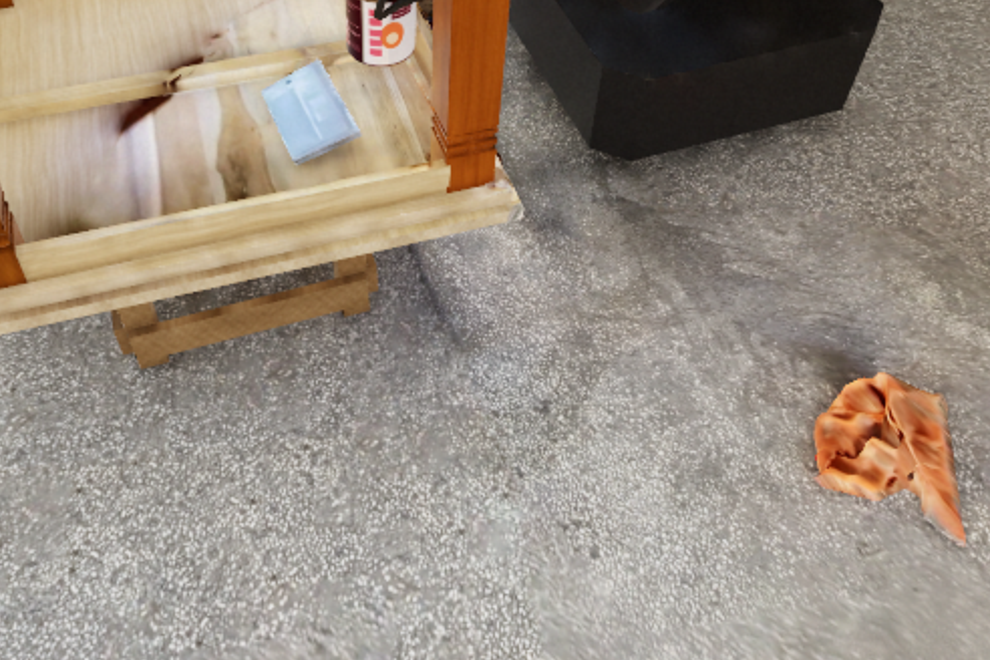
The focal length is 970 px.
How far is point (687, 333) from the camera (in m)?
1.697
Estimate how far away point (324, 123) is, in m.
1.448
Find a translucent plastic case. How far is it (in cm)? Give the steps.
Location: (316, 115)
Edge pixels: (277, 128), (339, 97)
Size in the image = sqrt((339 - 277)**2 + (128 - 97)**2) = 69 px
Actual size ~ 10.5 cm
Depth = focal length * actual size / size in the image = 970 * 10.5 / 69 = 147.6 cm
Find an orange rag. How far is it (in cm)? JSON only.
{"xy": [858, 433], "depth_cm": 154.5}
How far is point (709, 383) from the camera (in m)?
1.628
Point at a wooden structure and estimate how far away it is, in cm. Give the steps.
Location: (357, 282)
Edge pixels: (117, 341), (377, 283)
Size in the image = sqrt((377 - 117)**2 + (341 - 283)**2) = 266 px
Actual size ~ 44.7 cm
Depth = focal length * actual size / size in the image = 970 * 44.7 / 266 = 163.0 cm
